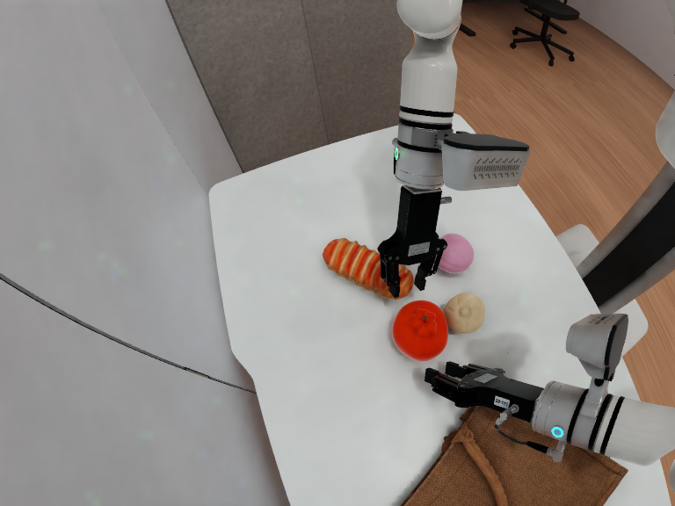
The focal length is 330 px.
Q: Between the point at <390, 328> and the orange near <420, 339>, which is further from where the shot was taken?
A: the point at <390, 328>
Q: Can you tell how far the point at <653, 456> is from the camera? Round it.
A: 14 centimeters
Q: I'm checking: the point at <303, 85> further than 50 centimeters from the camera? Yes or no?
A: yes
